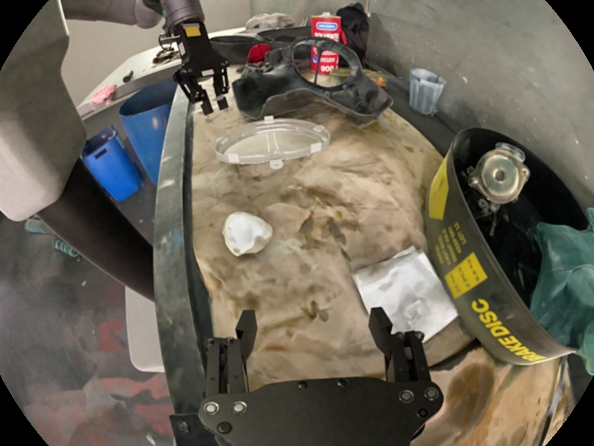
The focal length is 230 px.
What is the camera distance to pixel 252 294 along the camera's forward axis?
231 mm

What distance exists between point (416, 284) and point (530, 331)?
144 mm

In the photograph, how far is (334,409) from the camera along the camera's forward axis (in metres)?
0.06

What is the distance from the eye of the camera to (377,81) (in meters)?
0.52

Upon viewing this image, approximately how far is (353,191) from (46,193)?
43.1cm

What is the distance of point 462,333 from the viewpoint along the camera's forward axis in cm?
19.9

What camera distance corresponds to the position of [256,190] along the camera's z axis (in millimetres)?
326

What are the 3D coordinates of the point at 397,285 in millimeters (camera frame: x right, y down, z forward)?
(110, 68, 228)

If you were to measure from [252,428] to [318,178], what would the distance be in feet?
1.04

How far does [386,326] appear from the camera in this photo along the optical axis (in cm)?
11.0

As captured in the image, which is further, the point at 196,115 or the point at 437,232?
the point at 196,115

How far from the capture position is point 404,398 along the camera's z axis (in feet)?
0.19

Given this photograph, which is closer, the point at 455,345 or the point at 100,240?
the point at 455,345

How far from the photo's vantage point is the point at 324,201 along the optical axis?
309mm

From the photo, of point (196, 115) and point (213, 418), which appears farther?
point (196, 115)

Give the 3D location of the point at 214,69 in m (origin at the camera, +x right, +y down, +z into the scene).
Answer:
(-0.118, -0.221, 0.266)

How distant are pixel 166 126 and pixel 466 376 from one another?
1414 millimetres

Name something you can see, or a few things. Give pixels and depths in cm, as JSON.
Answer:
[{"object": "pink rag", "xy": [108, 89], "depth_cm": 62.1}, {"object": "silver carburettor", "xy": [499, 173], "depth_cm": 19.9}, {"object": "black cowl", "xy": [267, 87], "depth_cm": 47.6}, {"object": "blue plastic bin", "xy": [108, 168], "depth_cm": 111.3}]
